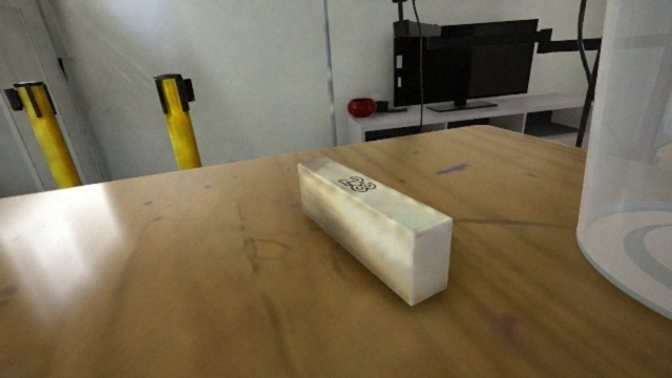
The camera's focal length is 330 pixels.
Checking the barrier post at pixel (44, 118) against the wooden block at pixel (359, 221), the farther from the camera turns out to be the barrier post.
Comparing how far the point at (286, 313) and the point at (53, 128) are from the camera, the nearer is the point at (286, 313).
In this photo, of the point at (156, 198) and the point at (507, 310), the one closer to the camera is the point at (507, 310).
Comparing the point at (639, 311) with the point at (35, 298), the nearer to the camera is the point at (639, 311).
